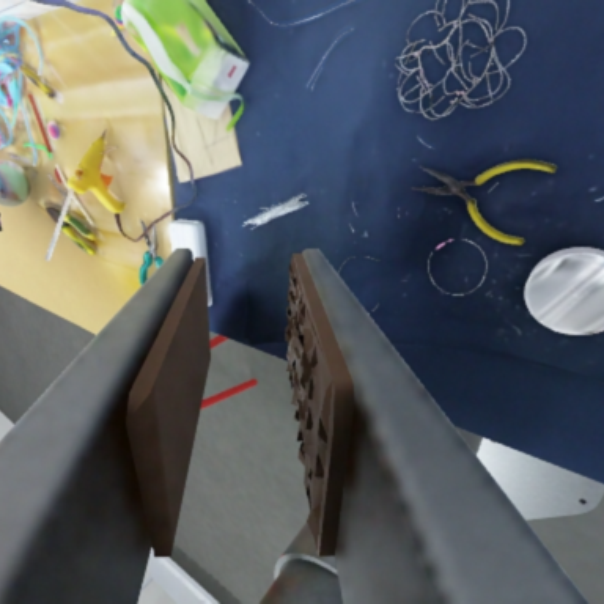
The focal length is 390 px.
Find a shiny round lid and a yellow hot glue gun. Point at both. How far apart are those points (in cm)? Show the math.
Shiny round lid: at (570, 274), depth: about 35.1 cm
Yellow hot glue gun: at (98, 186), depth: about 72.8 cm
Gap across the image: about 61.7 cm
Depth gap = 72.8 - 35.1 = 37.7 cm
Distance = sqrt(gap across the image^2 + depth gap^2) = sqrt(61.7^2 + 37.7^2) = 72.3 cm
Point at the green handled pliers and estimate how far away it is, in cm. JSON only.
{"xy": [147, 261], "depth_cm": 76.5}
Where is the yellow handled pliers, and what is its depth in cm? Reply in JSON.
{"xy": [472, 208], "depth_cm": 40.1}
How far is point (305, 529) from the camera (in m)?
0.475
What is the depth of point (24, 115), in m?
0.899
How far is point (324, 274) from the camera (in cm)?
6.6
